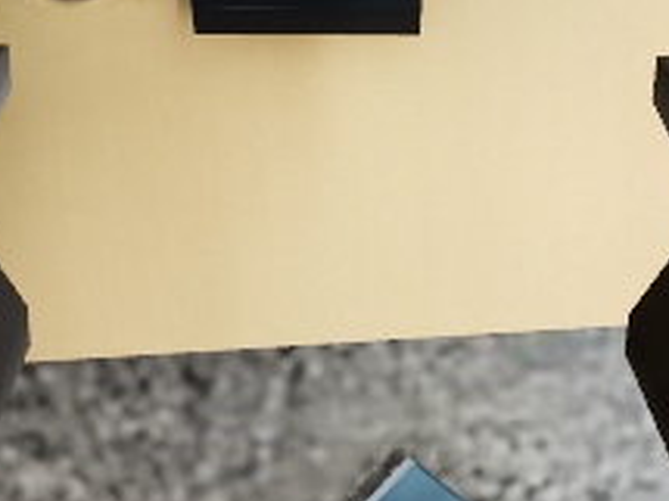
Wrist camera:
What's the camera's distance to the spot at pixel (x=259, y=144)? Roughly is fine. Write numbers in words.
Seven inches.
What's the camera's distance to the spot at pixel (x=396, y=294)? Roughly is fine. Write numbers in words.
Seven inches.
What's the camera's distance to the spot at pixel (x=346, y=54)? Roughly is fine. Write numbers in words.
Six inches.
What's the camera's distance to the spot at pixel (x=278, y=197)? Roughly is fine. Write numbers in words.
Seven inches.
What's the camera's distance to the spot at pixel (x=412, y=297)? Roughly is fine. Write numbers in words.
Seven inches.
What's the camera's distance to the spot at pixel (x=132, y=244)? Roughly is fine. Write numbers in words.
Seven inches.
